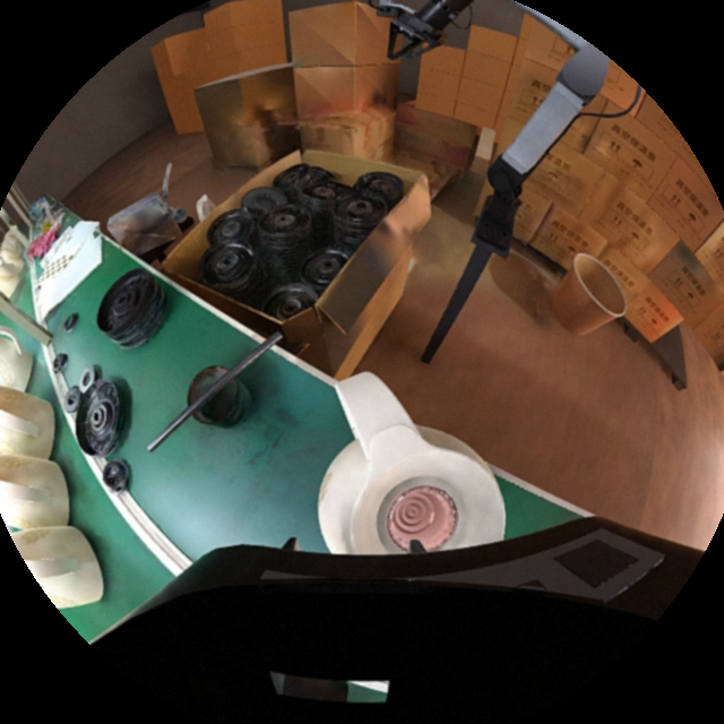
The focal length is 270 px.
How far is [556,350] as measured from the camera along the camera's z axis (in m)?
1.211

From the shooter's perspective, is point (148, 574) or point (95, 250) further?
point (95, 250)

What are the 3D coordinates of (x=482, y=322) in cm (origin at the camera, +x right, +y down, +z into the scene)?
(60.6, -19.6, 125.8)

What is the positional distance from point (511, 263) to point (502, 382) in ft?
2.765

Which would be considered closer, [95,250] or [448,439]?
[448,439]

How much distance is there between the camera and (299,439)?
0.323 metres

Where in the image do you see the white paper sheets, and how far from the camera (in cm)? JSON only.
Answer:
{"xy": [87, 230], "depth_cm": 56.0}

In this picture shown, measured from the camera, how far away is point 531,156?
1.003 feet

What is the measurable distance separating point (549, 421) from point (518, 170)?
1134 millimetres

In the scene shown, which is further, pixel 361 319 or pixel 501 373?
pixel 501 373

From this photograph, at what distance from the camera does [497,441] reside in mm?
1026

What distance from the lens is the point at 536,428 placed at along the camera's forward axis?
1046 mm

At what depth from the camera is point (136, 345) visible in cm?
36.0

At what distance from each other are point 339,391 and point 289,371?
8.13 inches

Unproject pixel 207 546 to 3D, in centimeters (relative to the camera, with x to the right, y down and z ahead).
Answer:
(-20.4, 24.5, 25.7)

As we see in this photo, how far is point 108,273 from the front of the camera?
1.487 feet

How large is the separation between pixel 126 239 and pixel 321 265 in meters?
0.865

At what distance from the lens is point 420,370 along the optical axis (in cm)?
115.1
